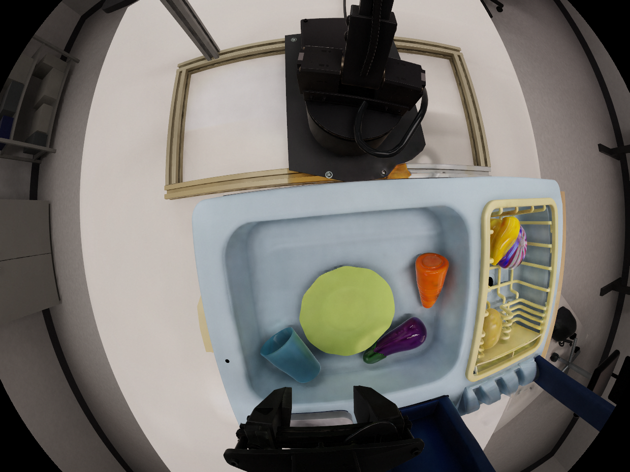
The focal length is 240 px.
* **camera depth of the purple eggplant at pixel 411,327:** 18.6 cm
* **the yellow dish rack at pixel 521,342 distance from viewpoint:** 16.0 cm
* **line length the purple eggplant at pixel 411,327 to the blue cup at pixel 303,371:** 10.1 cm
